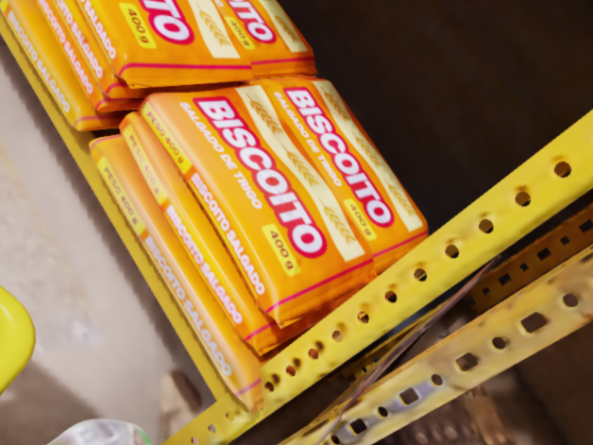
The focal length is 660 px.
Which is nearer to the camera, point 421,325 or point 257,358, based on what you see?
point 257,358

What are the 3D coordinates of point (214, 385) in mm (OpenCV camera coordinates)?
(-62, 124, 503)

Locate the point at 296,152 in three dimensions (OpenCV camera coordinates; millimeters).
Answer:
(0, -59, 559)

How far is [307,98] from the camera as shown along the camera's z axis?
64.8cm

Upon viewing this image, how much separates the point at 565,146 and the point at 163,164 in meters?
0.280

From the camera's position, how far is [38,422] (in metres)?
0.584

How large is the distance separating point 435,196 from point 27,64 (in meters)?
0.449

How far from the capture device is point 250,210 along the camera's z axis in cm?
47.3

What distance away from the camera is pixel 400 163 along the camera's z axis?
77.6cm

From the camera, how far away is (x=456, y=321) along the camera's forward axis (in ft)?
2.241

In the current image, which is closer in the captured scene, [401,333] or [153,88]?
[153,88]

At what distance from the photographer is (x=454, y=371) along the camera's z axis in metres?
0.407

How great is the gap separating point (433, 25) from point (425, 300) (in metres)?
0.426

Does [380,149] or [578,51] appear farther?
[380,149]

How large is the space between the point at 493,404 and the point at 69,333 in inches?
16.58

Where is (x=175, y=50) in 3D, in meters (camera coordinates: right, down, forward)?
(-0.093, -0.132, 0.505)

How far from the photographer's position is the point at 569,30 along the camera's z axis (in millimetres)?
642

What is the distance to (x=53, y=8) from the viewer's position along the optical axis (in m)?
0.518

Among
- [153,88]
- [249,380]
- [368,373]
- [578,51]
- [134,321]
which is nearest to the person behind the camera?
[249,380]

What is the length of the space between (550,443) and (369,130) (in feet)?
1.288

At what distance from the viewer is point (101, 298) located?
69.4cm

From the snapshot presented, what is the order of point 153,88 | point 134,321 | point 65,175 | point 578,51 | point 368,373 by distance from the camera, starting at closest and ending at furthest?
1. point 153,88
2. point 368,373
3. point 578,51
4. point 134,321
5. point 65,175

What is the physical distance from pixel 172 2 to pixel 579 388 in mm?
541
